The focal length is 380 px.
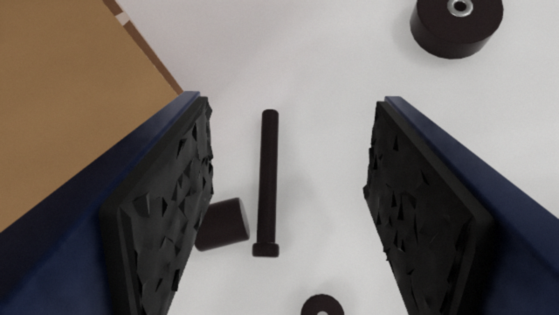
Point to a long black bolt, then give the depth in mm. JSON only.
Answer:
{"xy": [266, 244], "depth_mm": 107}

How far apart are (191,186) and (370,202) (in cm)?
4.0

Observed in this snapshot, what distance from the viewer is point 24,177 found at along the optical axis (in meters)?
0.100

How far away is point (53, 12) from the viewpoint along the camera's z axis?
6.8cm

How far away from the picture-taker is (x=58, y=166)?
0.345ft

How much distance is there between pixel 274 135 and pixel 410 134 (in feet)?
0.193

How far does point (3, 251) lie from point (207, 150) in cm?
5.6

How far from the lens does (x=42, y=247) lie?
0.109 ft

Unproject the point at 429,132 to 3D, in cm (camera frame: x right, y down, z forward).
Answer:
(2.5, -0.4, 6.4)

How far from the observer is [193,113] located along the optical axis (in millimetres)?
74

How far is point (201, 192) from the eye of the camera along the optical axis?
7.8 cm

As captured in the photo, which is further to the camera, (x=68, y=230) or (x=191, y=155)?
(x=191, y=155)

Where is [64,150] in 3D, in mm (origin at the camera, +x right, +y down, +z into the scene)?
(-57, -2, 101)

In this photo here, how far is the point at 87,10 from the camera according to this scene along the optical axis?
72 millimetres

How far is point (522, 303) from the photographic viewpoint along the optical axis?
0.035 metres

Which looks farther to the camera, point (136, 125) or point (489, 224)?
point (136, 125)

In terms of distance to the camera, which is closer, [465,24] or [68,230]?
[68,230]
